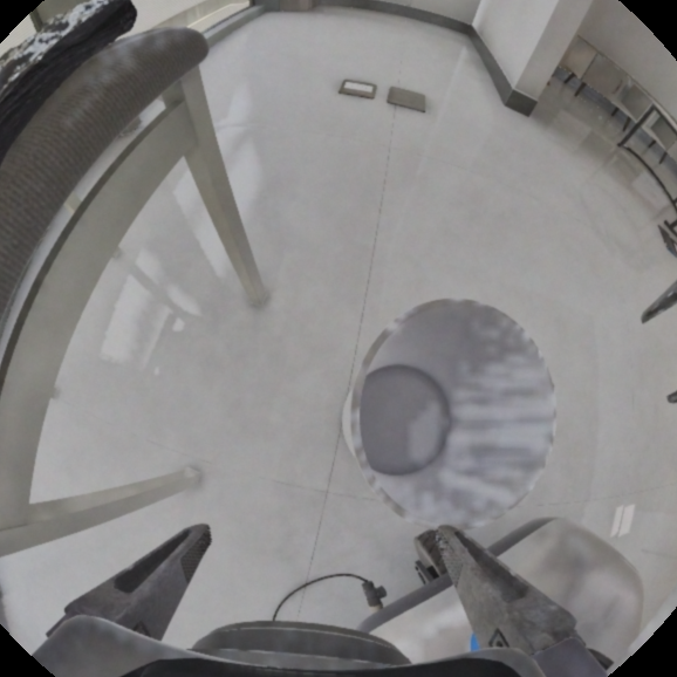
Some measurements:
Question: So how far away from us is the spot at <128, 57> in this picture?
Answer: 3.1 inches

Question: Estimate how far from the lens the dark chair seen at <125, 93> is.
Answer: 3.3 inches

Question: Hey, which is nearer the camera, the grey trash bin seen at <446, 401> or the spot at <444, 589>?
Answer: The spot at <444, 589>

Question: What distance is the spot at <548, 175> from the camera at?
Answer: 29.2 inches

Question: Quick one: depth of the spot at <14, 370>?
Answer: 3.7 inches

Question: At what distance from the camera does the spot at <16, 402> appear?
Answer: 3.8 inches

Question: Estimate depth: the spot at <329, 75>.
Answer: 31.0 inches

